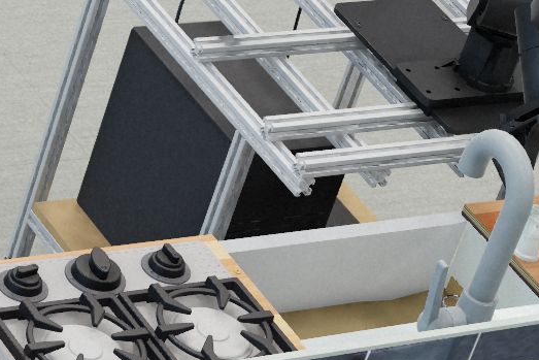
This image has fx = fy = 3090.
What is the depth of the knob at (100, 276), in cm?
296.1
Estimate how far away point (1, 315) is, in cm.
274.7
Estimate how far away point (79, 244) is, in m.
3.546
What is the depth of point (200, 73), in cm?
329.2
